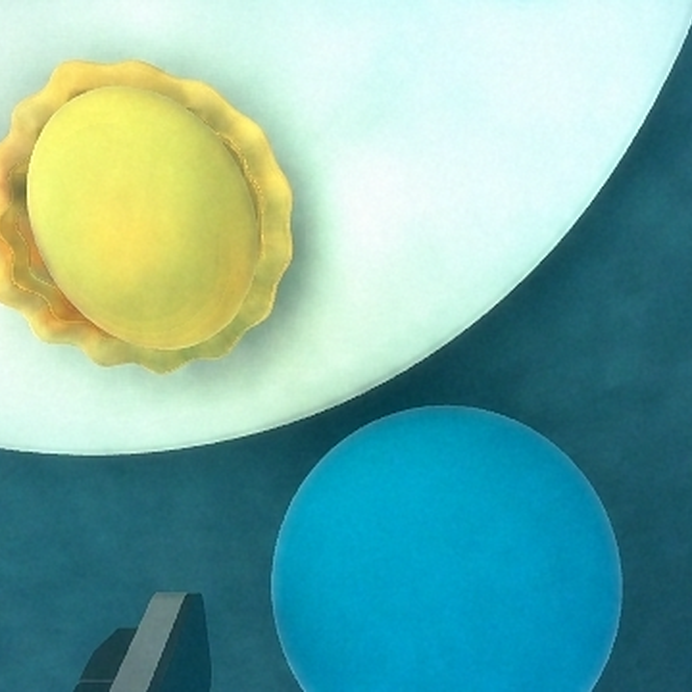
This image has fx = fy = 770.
distance from fingertips to the spot at pixel (127, 475) ... 7.4 cm
Wrist image vertical direction from the tool axis for the spot at pixel (256, 685) ... down
the spot at pixel (256, 685) horizontal side vs hand ... left
depth to the spot at pixel (256, 685) ... 18.8 cm
